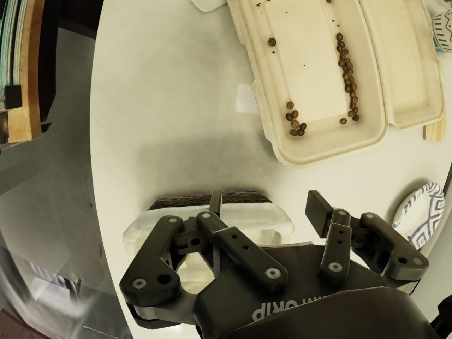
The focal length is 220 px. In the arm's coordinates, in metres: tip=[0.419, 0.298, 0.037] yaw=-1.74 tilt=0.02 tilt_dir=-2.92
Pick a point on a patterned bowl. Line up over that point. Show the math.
Patterned bowl: pixel (421, 210)
Spot straight below the gripper: (250, 162)
Error right in the picture ≈ 0.359 m
Error up in the picture ≈ -0.088 m
Picture right, in the arm's axes = (cos(yaw), sin(yaw)) = (cos(-1.74), sin(-1.74)) = (-0.168, -0.986)
Picture up, in the arm's axes = (-sin(yaw), cos(yaw)) = (0.986, -0.168)
Move = error right * picture right + error up * picture up = 0.359 * (-0.168, -0.986) + (-0.088) * (0.986, -0.168) = (-0.147, -0.339) m
Goal = tip + move = (0.419, 0.298) + (-0.147, -0.339) = (0.272, -0.041) m
Distance to move = sqrt((-0.147)^2 + (-0.339)^2) = 0.369 m
Lined up already (within 0.02 m)? 0.369 >= 0.02, so no
